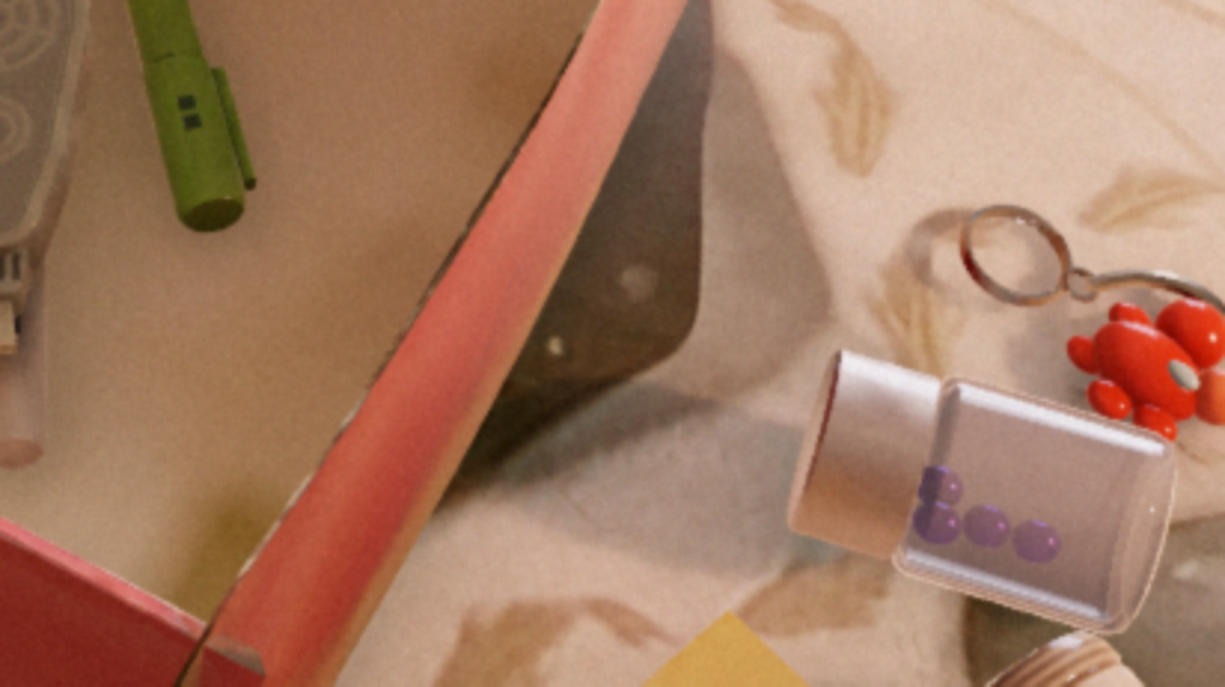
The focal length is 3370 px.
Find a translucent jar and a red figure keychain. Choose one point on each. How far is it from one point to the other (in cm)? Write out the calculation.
Translucent jar: at (1012, 504), depth ≈ 64.6 cm
Red figure keychain: at (1178, 376), depth ≈ 69.1 cm
Difference in the image plane ≈ 4.9 cm
Depth difference = 69.1 - 64.6 = 4.5 cm
Total distance = √(difference in the image plane² + depth difference²) = √(4.9² + 4.5²) = 6.7 cm
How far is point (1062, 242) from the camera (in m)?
0.72
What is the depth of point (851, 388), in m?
0.66
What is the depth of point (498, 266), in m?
0.64
